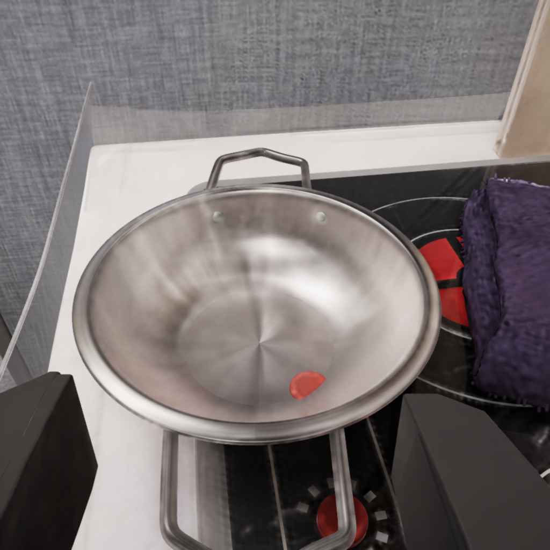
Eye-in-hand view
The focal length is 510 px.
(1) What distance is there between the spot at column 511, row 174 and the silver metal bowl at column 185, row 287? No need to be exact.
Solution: 6in
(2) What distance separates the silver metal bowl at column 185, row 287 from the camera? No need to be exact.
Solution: 7in
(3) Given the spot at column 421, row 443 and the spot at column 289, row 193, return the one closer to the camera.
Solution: the spot at column 421, row 443
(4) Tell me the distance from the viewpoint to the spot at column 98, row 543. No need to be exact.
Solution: 5in
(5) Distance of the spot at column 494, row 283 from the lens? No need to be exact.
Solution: 7in
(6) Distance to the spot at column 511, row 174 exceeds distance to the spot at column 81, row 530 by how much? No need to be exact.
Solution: 5in
